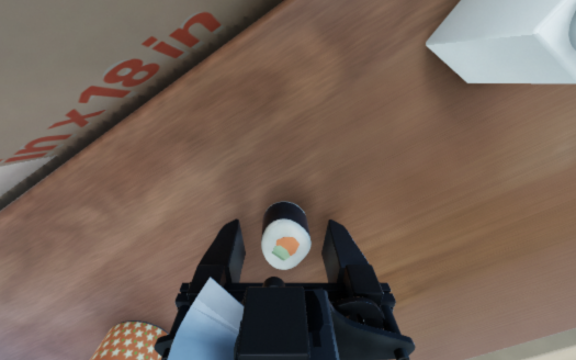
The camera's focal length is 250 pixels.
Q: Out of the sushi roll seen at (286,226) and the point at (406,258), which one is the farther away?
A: The point at (406,258)
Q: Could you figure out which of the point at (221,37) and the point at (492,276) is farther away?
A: The point at (492,276)
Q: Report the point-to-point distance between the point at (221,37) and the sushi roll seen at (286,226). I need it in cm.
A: Around 11.6 cm
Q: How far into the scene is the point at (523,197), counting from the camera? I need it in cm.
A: Around 17.0 cm
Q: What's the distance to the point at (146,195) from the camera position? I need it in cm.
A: Around 16.2 cm
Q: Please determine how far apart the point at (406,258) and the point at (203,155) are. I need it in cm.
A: Around 16.5 cm
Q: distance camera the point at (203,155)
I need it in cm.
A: Around 15.0 cm
